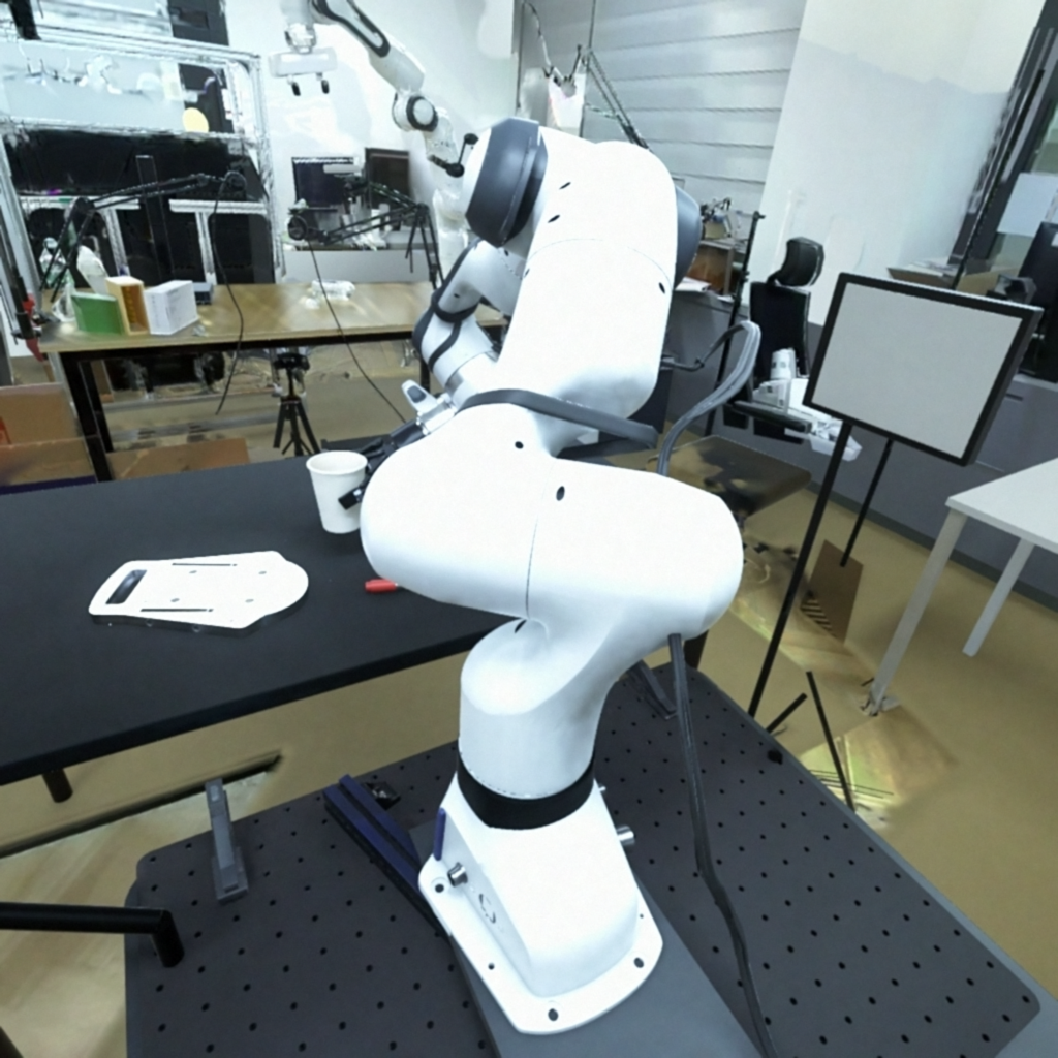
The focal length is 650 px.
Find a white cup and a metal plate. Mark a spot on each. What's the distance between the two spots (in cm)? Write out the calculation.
White cup: pixel (323, 467), depth ~ 102.6 cm
Metal plate: pixel (273, 589), depth ~ 94.8 cm
Difference across the image ~ 19.2 cm
Depth difference = 102.6 - 94.8 = 7.8 cm
Total distance = sqrt(difference across the image**2 + depth difference**2) = sqrt(19.2**2 + 7.8**2) = 20.7 cm
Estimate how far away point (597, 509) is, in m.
0.387
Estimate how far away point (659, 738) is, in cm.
76.5
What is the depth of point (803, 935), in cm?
57.8
